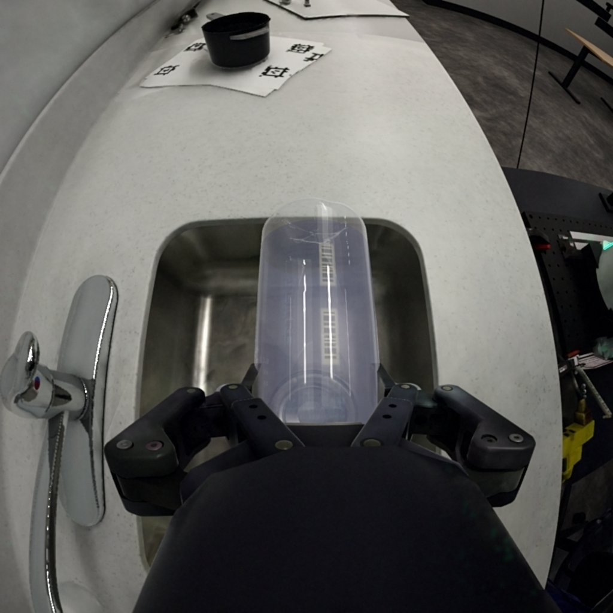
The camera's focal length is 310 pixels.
Question: Which of the white paper sheet at 285,61 and the tap base plate at 96,305 is the camera farther from?
Answer: white paper sheet

Question: Which of the chrome tap spout at 49,464 and the black pot at 230,35 is the camera farther from?
Answer: black pot

Question: Which of the chrome tap handle at 36,394 and the spot at 218,357 is the camera farther from?
Answer: spot at 218,357

